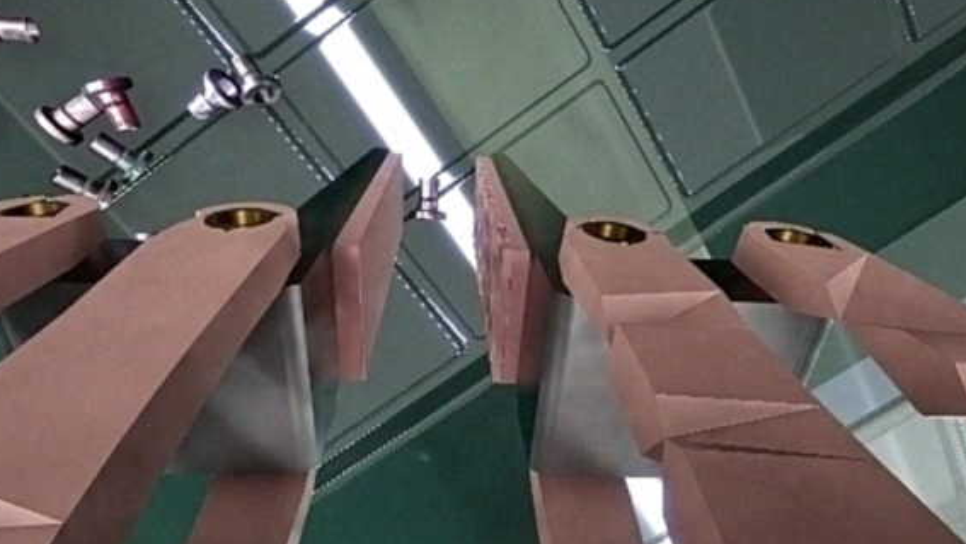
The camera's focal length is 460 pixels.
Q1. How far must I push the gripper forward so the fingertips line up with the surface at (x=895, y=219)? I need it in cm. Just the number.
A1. 2.4

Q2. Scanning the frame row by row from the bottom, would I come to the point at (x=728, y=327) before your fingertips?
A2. yep

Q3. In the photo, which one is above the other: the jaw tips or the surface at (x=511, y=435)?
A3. the jaw tips

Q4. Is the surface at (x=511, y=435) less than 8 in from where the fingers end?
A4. yep

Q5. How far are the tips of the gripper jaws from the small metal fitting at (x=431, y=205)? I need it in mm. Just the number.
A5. 7

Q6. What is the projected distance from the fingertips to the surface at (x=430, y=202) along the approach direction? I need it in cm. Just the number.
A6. 0.6

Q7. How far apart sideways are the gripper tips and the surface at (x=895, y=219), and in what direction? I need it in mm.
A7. right: 138

